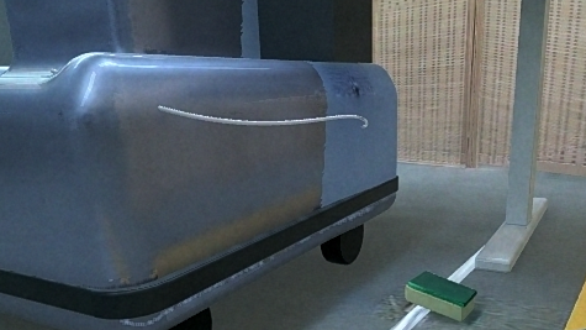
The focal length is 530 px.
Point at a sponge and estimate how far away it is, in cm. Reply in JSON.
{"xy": [433, 287], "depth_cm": 85.0}
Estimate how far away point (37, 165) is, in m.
0.503
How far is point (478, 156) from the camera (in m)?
2.183
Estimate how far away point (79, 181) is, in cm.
48.6
